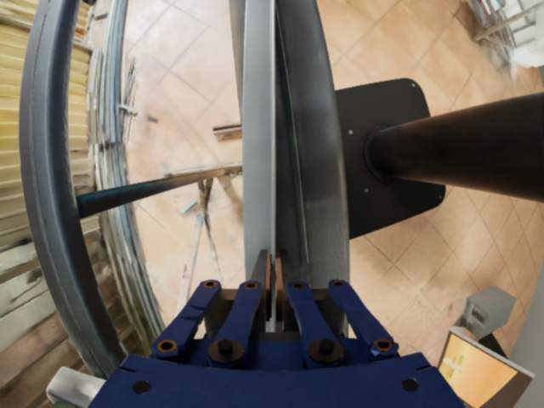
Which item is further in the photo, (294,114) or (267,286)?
(294,114)

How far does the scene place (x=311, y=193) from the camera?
0.163m

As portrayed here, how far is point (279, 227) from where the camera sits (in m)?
0.168

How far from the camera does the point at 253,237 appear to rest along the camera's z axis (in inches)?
6.52

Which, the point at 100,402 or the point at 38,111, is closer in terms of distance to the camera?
the point at 100,402

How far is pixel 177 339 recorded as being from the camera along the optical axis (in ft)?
0.208

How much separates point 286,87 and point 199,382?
16.4cm

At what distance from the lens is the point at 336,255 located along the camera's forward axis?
0.558 feet

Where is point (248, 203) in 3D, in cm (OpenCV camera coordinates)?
(-1.6, 0.0, 16.2)

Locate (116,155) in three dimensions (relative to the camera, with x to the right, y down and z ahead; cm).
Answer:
(-80.7, -24.8, 106.4)

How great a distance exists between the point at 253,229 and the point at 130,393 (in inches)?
5.22

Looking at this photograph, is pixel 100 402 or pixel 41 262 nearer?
pixel 100 402

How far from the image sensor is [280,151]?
6.28 inches

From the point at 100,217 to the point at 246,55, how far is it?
137.2 centimetres

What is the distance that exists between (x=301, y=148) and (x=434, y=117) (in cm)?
43.2

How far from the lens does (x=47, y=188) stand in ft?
0.526

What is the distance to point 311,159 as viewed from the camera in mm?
159

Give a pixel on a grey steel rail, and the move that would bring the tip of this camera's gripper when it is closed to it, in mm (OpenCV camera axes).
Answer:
(77, 318), offset (-212, 82, 21)
